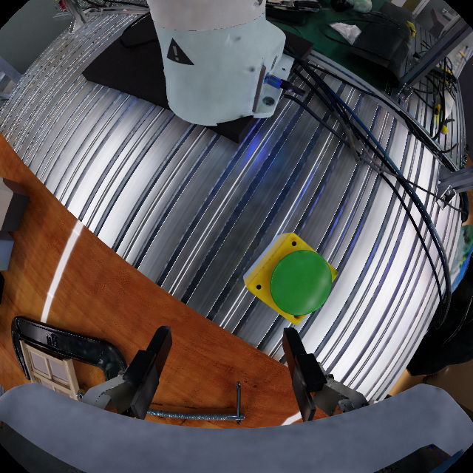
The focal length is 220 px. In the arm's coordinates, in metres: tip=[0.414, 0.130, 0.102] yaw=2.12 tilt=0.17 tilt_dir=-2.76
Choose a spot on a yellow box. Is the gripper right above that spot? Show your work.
Yellow box: at (295, 279)
Spot straight below the gripper: (227, 299)
Error right in the image ≈ 0.060 m
Error up in the image ≈ 0.039 m
Image right, in the arm's axes = (cos(yaw), sin(yaw)) = (cos(2.12), sin(2.12)) = (-0.522, 0.853)
Image up, in the arm's axes = (-sin(yaw), cos(yaw)) = (-0.853, -0.522)
Move = error right × image right + error up × image up = 0.060 × (-0.522, 0.853) + 0.039 × (-0.853, -0.522) = (-0.065, 0.031) m
Target = tip + move = (0.414, 0.130) + (-0.065, 0.031) = (0.349, 0.161) m
Length of the move = √((-0.065)² + 0.031²) = 0.072 m
Lined up (within 0.02 m)? 0.072 ≥ 0.02, so no
